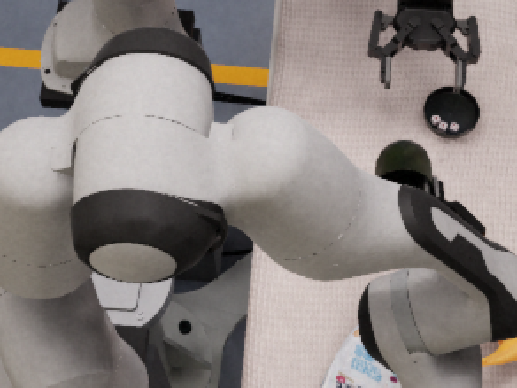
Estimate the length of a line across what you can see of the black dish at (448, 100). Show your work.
Physical size ≈ 8.2 cm
Edge pixels: (423, 113), (479, 113)
Apparent size = 479 - 423 = 56 px
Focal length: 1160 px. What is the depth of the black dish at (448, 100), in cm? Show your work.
Depth = focal length × physical size / apparent size = 1160 × 8.2 / 56 = 169.9 cm
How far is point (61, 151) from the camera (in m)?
0.94
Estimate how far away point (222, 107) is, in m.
2.52
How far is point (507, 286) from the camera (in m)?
1.14
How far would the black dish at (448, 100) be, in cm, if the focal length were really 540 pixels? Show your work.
Depth = focal length × physical size / apparent size = 540 × 8.2 / 56 = 79.1 cm
